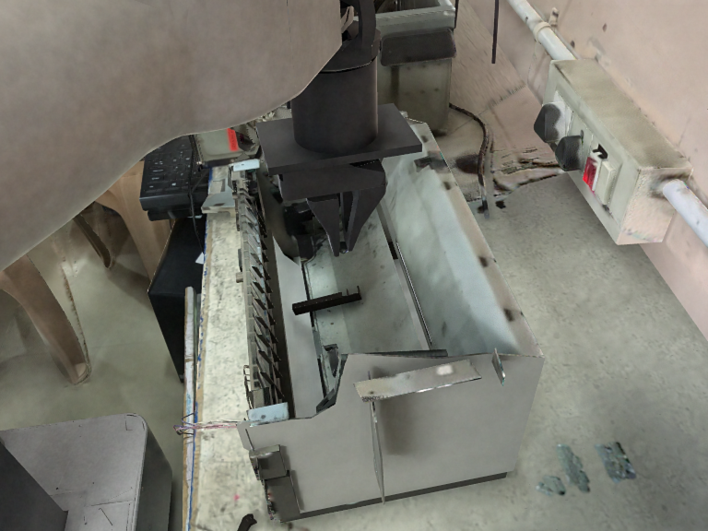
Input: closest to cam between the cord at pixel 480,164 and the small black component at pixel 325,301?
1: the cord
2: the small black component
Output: 2: the small black component
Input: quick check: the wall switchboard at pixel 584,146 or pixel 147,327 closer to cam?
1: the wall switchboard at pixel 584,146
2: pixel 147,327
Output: 1: the wall switchboard at pixel 584,146
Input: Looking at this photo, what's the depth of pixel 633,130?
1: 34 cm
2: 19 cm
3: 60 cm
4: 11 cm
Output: 3: 60 cm
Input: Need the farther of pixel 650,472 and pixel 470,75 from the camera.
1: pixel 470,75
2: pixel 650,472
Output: 1: pixel 470,75
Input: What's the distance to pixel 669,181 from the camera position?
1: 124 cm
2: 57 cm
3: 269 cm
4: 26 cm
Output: 2: 57 cm
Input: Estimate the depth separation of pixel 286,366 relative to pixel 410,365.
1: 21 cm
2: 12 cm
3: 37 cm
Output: 2: 12 cm
